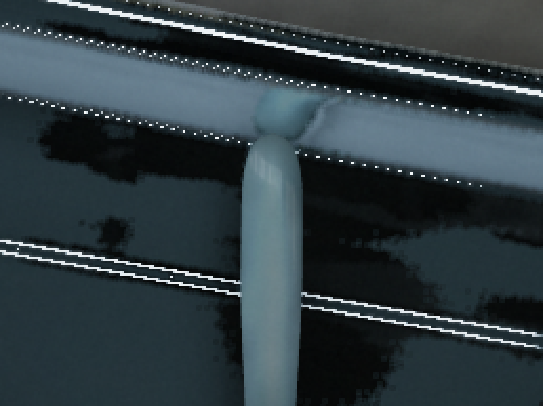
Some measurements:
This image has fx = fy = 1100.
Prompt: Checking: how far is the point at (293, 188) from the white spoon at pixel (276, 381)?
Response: 3.9 centimetres.

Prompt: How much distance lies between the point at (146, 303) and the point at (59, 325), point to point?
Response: 1.8 centimetres.

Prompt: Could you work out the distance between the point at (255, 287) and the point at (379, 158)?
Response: 3.5 centimetres.

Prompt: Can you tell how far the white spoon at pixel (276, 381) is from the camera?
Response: 21.9 centimetres.

